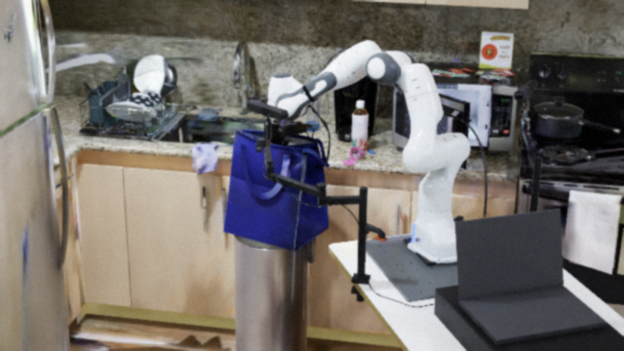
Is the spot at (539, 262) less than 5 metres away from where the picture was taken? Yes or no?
Yes
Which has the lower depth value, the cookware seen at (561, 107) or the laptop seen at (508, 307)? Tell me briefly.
Going with the laptop.
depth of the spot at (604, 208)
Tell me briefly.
I'd say 3.78 metres.
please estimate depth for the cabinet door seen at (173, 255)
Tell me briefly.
The cabinet door seen at (173, 255) sits about 4.39 metres away.
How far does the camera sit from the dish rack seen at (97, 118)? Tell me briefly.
Its depth is about 4.41 metres.
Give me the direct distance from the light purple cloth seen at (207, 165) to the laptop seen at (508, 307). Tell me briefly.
Around 1.59 metres.
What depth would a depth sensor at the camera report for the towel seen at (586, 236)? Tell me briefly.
Approximately 3.82 metres.
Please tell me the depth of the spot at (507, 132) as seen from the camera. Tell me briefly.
4.10 metres.
